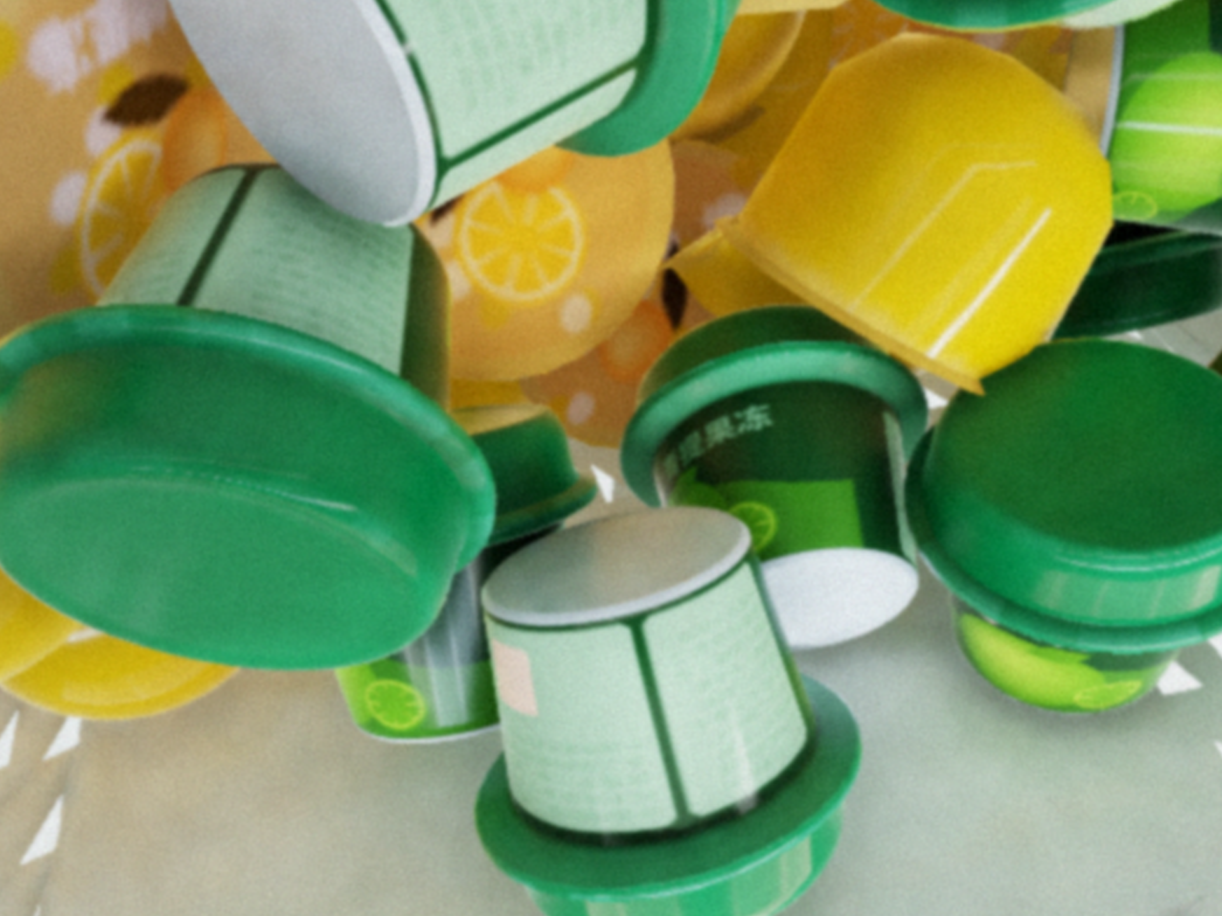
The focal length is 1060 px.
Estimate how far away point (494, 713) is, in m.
0.18
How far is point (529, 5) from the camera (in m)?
0.10
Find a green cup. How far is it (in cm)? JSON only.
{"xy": [690, 823], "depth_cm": 14.0}
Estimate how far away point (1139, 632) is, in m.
0.15
